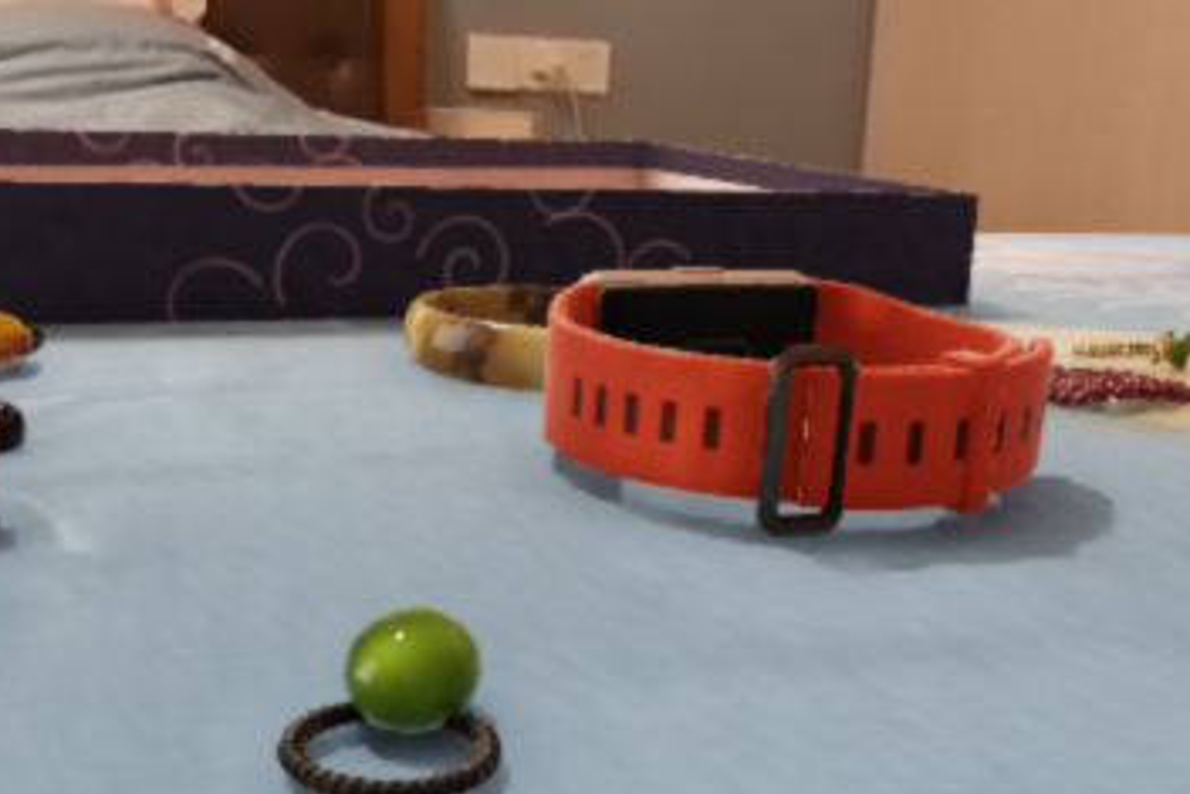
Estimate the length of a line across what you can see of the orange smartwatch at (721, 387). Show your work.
True size ≈ 7.3 cm
Opposite edges: (548, 344), (1034, 466)
Size in pixels = √((1034 − 548)² + (466 − 344)²) = 501 px
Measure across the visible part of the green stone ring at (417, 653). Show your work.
True size ≈ 1.9 cm
Opposite edges: (281, 738), (476, 691)
Size in pixels = √((476 − 281)² + (738 − 691)²) = 201 px
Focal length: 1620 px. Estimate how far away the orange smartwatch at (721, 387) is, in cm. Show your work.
Depth = focal length × true size / size in pixels = 1620 × 7.3 / 501 = 23.6 cm
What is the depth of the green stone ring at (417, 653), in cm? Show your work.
Depth = focal length × true size / size in pixels = 1620 × 1.9 / 201 = 15.3 cm
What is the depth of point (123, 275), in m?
0.348
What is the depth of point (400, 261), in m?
0.376
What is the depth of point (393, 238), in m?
0.374
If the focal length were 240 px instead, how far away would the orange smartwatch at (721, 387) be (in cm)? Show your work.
Depth = focal length × true size / size in pixels = 240 × 7.3 / 501 = 3.5 cm
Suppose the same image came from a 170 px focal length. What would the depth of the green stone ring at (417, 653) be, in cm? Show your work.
Depth = focal length × true size / size in pixels = 170 × 1.9 / 201 = 1.6 cm
